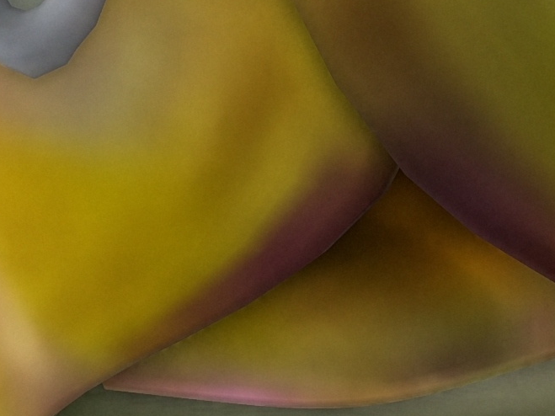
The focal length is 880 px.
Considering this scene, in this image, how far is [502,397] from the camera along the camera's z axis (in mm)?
72

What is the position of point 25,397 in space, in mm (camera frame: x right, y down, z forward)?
(-10, 8, 36)

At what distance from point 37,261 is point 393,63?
18mm

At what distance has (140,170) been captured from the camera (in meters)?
0.026

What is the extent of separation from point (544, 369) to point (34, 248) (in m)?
0.052

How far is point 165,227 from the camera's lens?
0.087ft

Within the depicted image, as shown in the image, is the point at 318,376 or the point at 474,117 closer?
the point at 474,117

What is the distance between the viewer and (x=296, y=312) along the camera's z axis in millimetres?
56

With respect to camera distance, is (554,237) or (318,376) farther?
(318,376)

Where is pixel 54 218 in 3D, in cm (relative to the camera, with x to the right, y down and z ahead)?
(-0.8, 0.0, 3.0)

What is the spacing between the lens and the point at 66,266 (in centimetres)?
3.1

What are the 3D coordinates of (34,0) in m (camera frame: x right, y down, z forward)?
(-0.008, -0.007, 0.028)

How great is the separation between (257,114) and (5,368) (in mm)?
19

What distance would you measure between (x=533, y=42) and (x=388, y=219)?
0.099 feet

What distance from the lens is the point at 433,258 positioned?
5.2 centimetres

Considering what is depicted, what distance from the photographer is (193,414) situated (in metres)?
0.072

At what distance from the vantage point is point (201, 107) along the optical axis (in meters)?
0.024

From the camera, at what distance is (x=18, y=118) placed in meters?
0.030
